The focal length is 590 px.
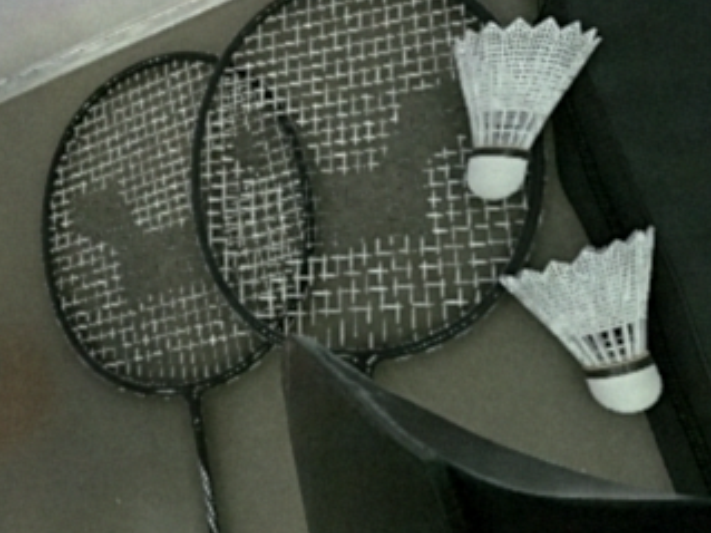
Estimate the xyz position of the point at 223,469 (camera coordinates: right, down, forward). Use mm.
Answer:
(-87, 128, 351)

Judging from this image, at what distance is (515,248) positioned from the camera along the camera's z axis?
363 mm

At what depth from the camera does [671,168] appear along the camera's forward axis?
351 mm

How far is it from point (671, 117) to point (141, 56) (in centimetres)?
33.0

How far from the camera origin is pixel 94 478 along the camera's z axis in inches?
13.97

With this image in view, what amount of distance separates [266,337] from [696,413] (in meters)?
0.204

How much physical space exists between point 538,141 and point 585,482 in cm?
31.8

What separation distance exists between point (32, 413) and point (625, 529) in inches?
16.30

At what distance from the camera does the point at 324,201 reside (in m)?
0.391

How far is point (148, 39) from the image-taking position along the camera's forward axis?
17.32 inches

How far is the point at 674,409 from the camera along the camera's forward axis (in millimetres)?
336

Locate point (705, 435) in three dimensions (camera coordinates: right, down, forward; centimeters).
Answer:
(14.4, 8.1, 32.7)

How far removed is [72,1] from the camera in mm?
418

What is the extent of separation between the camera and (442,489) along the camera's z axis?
0.262 ft

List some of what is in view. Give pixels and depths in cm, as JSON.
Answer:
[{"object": "white shuttlecock", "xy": [627, 380], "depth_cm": 32.3}]
